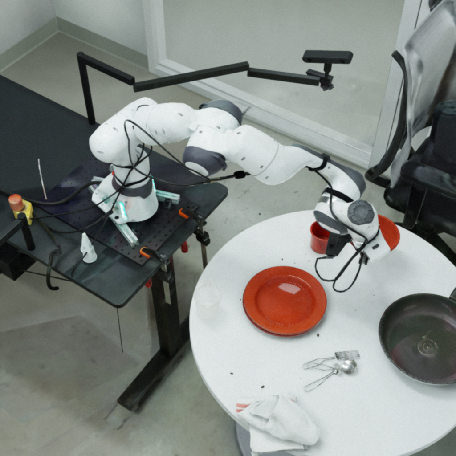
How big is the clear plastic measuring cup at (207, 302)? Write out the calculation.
Actual size ≈ 11.5 cm
Edge pixels: (207, 281), (207, 319)
Size in pixels = 319 − 281 = 38 px
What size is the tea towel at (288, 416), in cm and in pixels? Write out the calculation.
Actual size ≈ 21.0 cm
Edge pixels: (250, 399), (320, 431)
Size in pixels = √((320 − 250)² + (431 − 399)²) = 77 px
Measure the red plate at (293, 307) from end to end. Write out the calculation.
Actual size ≈ 25.8 cm
Edge pixels: (243, 300), (326, 300)
Size in pixels = 326 − 243 = 83 px
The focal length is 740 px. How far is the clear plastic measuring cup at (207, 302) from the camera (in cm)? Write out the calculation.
Depth = focal length × actual size / size in pixels = 740 × 11.5 / 38 = 223.9 cm
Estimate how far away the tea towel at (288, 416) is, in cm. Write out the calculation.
Depth = focal length × actual size / size in pixels = 740 × 21.0 / 77 = 201.8 cm
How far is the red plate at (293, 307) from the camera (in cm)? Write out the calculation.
Depth = focal length × actual size / size in pixels = 740 × 25.8 / 83 = 230.0 cm
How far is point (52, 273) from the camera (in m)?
3.30
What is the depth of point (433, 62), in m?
2.71
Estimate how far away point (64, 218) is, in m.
2.42
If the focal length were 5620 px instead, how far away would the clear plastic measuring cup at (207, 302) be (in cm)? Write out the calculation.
Depth = focal length × actual size / size in pixels = 5620 × 11.5 / 38 = 1700.8 cm
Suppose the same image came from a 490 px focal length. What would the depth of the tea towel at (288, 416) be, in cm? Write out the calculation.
Depth = focal length × actual size / size in pixels = 490 × 21.0 / 77 = 133.6 cm
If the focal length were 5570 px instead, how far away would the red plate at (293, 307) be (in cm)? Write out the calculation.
Depth = focal length × actual size / size in pixels = 5570 × 25.8 / 83 = 1731.4 cm
